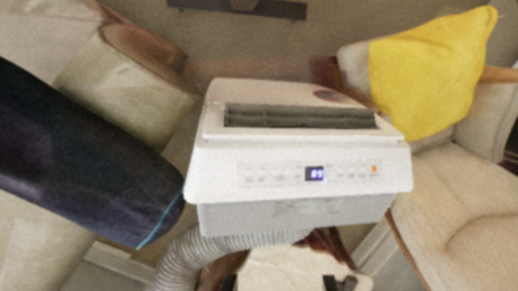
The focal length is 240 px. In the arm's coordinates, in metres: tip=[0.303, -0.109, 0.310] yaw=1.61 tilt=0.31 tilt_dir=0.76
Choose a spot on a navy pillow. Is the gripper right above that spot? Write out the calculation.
Navy pillow: at (71, 162)
Where the gripper would land: (246, 134)
Offset right in the picture ≈ -0.271 m
Offset up in the picture ≈ -0.017 m
Picture right, in the arm's axes = (cos(yaw), sin(yaw)) = (cos(1.61), sin(1.61)) = (-0.039, 0.999)
Picture up, in the arm's axes = (-sin(yaw), cos(yaw)) = (-0.999, -0.039)
Move = offset right × picture right + offset up × picture up = -0.271 × (-0.039, 0.999) + (-0.017) × (-0.999, -0.039) = (0.028, -0.270) m
Target = tip + move = (0.303, -0.109) + (0.028, -0.270) = (0.331, -0.379) m
Distance to move = √(0.028² + (-0.270)²) = 0.271 m
Lined up (within 0.02 m)? 0.271 ≥ 0.02, so no
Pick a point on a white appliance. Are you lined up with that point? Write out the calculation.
White appliance: at (342, 161)
Where the gripper would land: (246, 134)
Offset right in the picture ≈ 0.193 m
Offset up in the picture ≈ -0.064 m
Picture right, in the arm's axes = (cos(yaw), sin(yaw)) = (cos(1.61), sin(1.61)) = (-0.039, 0.999)
Picture up, in the arm's axes = (-sin(yaw), cos(yaw)) = (-0.999, -0.039)
Move = offset right × picture right + offset up × picture up = 0.193 × (-0.039, 0.999) + (-0.064) × (-0.999, -0.039) = (0.056, 0.195) m
Target = tip + move = (0.303, -0.109) + (0.056, 0.195) = (0.359, 0.086) m
Distance to move = √(0.056² + 0.195²) = 0.203 m
Lined up (within 0.02 m)? 0.203 ≥ 0.02, so no
